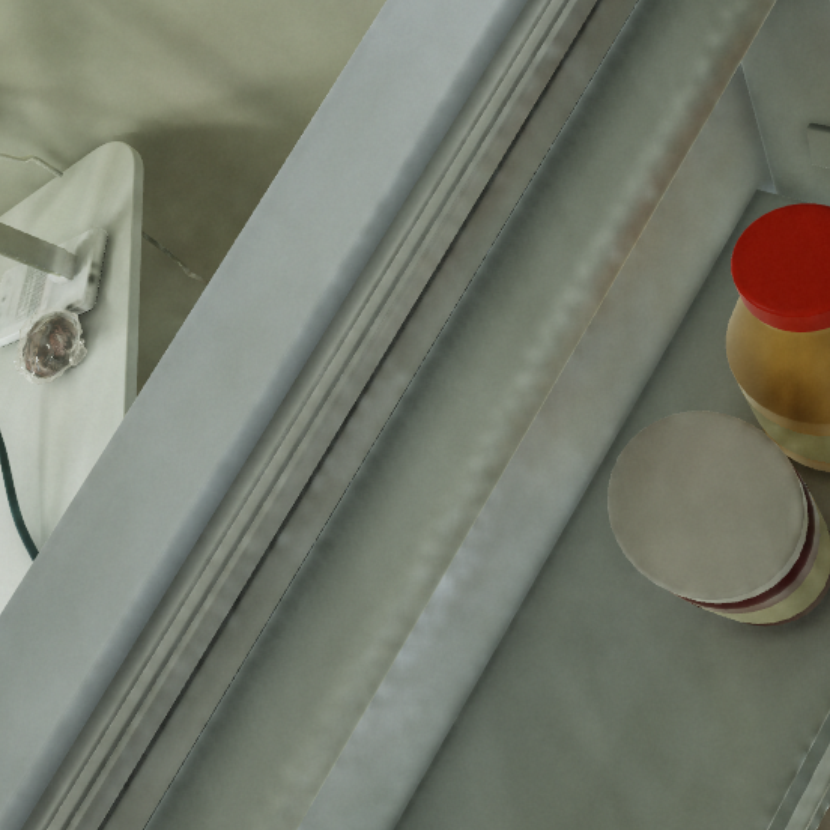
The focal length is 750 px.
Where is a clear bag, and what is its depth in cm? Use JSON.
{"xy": [44, 328], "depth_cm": 77.6}
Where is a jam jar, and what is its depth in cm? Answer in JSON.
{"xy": [684, 519], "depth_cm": 25.6}
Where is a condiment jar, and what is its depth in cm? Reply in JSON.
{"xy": [793, 275], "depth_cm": 23.4}
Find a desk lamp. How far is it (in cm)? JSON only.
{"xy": [65, 289], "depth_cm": 82.9}
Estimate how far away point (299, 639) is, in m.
0.24
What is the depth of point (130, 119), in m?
0.93
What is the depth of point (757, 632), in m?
0.34
